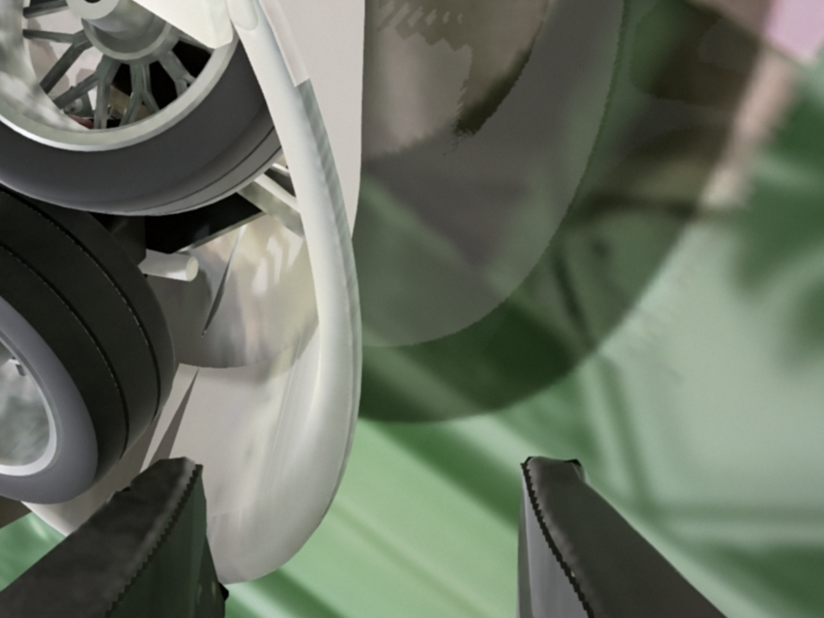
[INFO] TCP to pixel 346,145 along tool axis: 4 cm
[INFO] claw alignment to pixel 346,145: 0 cm left, 2 cm up
[INFO] pixel 692,363 lateral offset from jaws: 4 cm right
